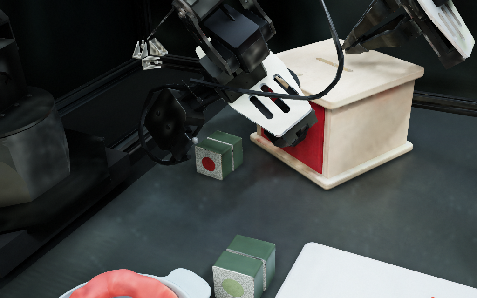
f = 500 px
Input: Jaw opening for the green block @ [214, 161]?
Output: 4 centimetres
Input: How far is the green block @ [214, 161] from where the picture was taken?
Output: 57 centimetres
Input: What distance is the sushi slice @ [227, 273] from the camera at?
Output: 41 centimetres
